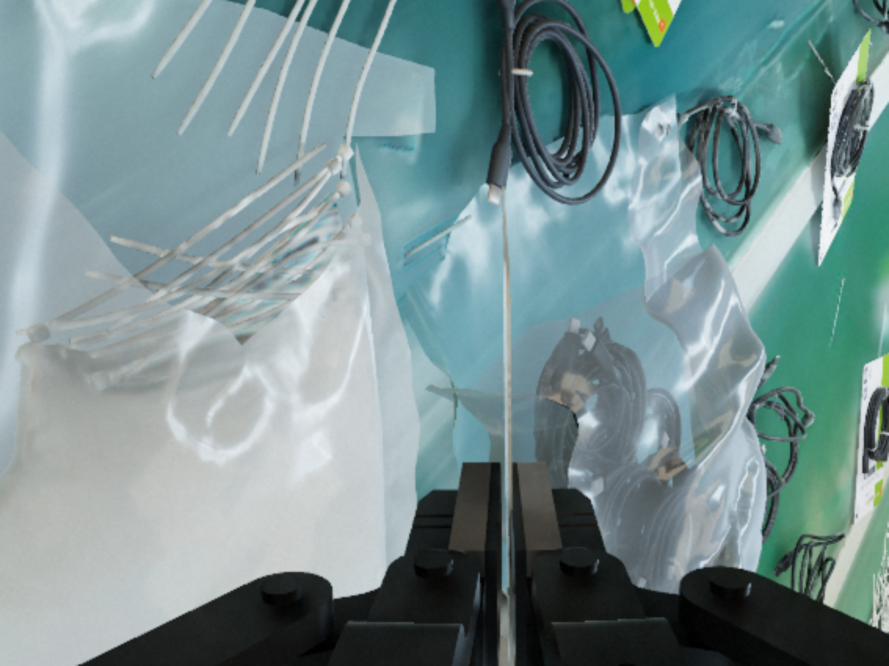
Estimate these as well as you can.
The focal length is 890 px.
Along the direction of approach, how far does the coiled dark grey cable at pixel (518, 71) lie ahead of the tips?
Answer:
26.9 centimetres
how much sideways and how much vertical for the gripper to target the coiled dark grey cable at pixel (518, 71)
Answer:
right by 0.7 centimetres and up by 9.3 centimetres
